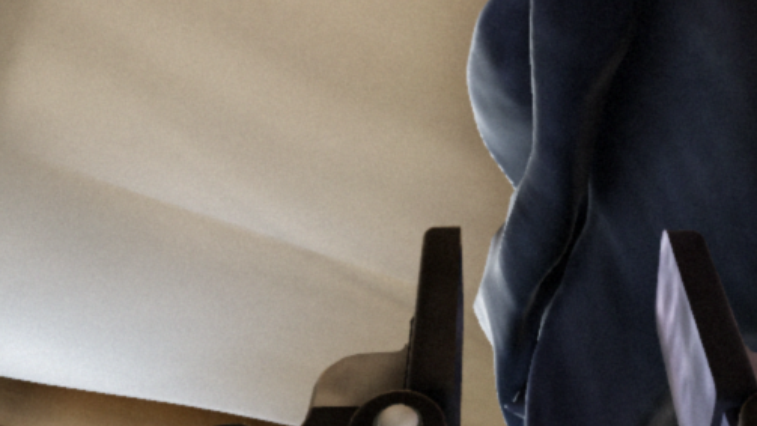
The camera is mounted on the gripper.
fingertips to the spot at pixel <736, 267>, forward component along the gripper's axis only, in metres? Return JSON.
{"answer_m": 0.008}
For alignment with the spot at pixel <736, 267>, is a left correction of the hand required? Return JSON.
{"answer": false}
